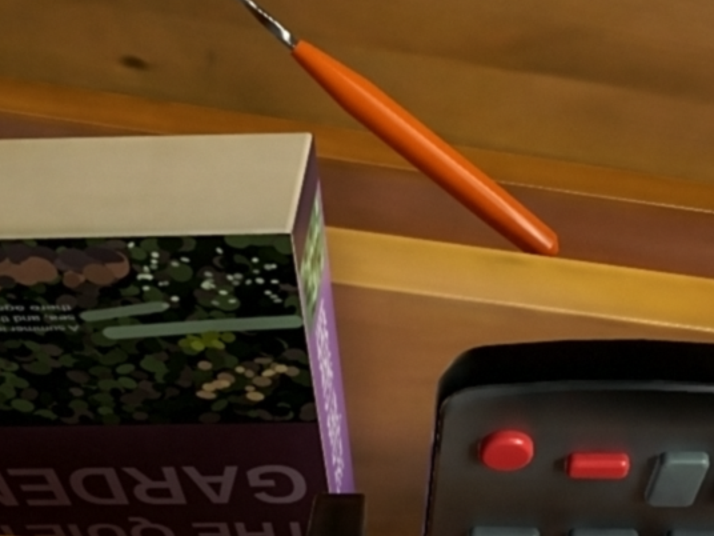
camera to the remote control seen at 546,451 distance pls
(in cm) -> I'd estimate 14.5 cm.
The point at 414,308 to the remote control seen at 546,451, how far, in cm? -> Looks like 13.6 cm.
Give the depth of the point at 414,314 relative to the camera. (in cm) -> 28.1 cm or so.
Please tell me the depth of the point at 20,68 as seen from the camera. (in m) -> Depth: 0.434 m.
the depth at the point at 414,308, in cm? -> I'd estimate 27.9 cm.
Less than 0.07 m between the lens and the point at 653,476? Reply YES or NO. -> NO
